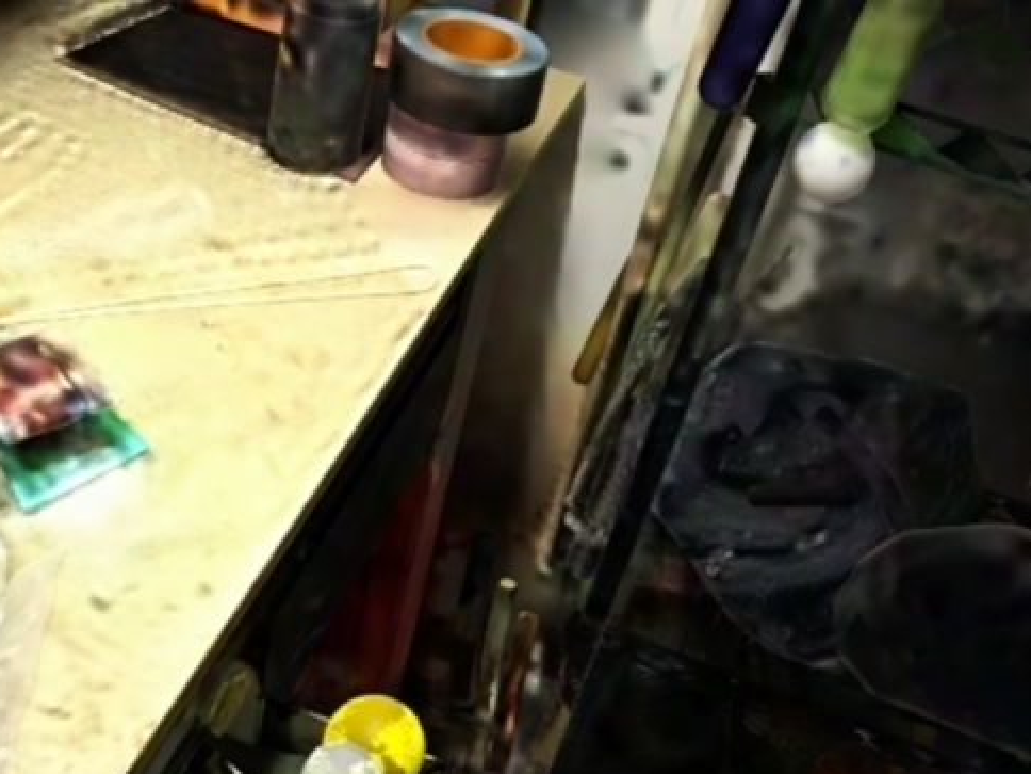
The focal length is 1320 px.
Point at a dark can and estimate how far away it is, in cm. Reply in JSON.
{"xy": [314, 45], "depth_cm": 111.0}
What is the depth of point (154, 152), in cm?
116.9
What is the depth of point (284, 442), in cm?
89.7
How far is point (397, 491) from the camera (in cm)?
120.2
